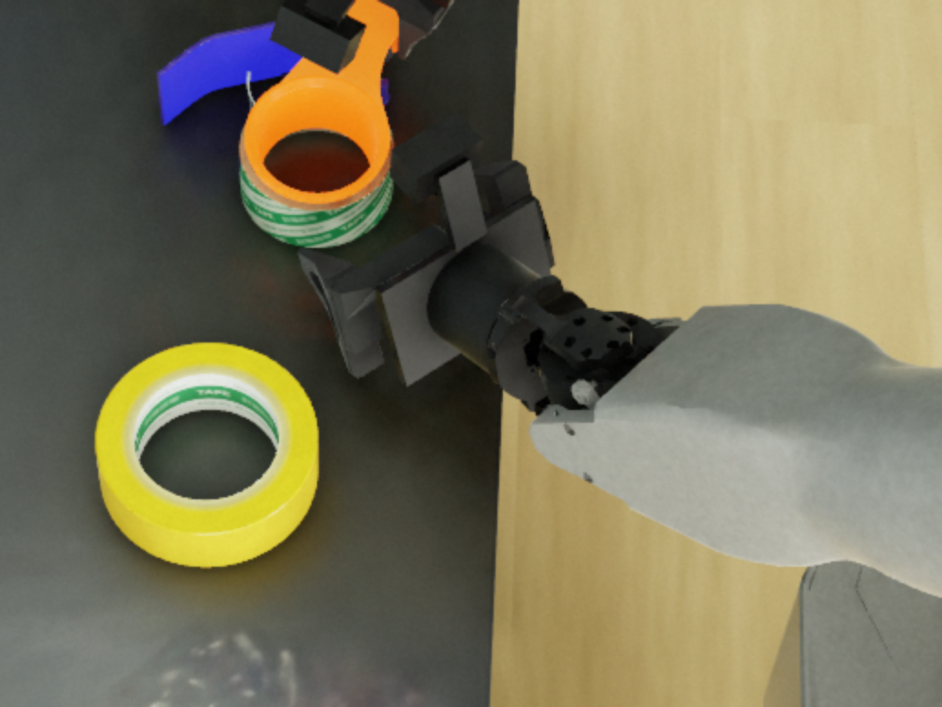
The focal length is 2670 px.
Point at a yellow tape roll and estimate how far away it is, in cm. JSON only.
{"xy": [219, 536], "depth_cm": 138.2}
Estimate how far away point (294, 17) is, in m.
1.42
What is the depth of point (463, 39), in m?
1.60
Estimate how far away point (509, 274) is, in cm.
138.7
